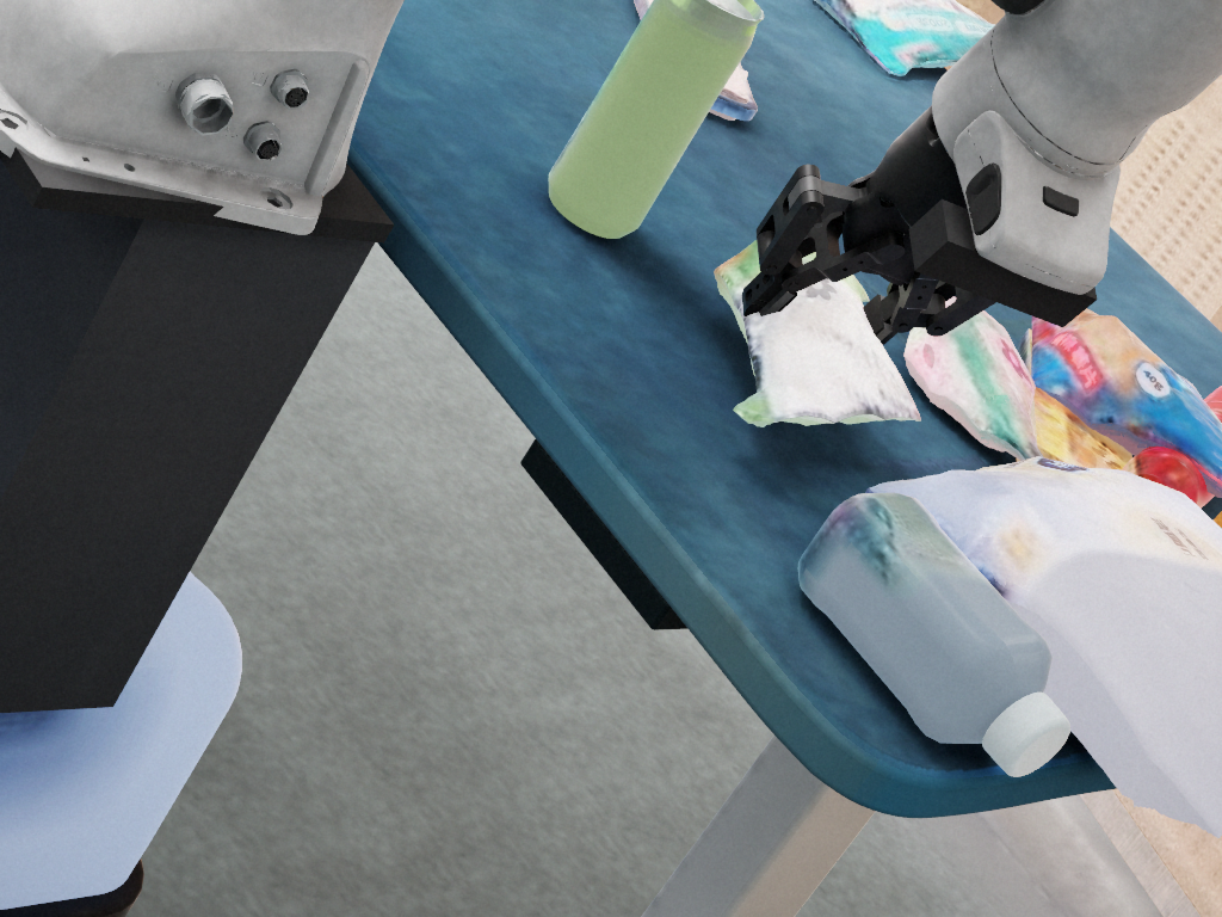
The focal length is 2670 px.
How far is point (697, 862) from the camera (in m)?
1.65
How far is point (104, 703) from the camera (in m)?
1.49
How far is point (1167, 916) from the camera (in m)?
2.60
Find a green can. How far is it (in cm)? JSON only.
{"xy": [596, 170], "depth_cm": 142.6}
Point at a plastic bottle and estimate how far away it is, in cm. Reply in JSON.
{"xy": [864, 543], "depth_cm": 121.6}
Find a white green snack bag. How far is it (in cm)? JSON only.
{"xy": [850, 373], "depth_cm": 135.6}
